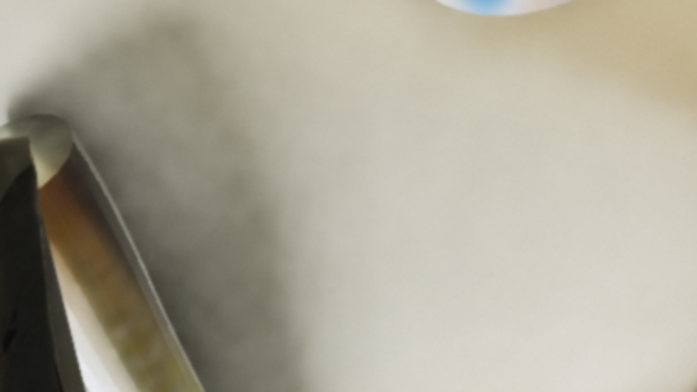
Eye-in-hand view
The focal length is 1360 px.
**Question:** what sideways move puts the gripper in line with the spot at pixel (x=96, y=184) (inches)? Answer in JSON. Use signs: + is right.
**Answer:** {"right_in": -1.7}

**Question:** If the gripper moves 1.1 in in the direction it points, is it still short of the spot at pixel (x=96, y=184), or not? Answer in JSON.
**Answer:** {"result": true}

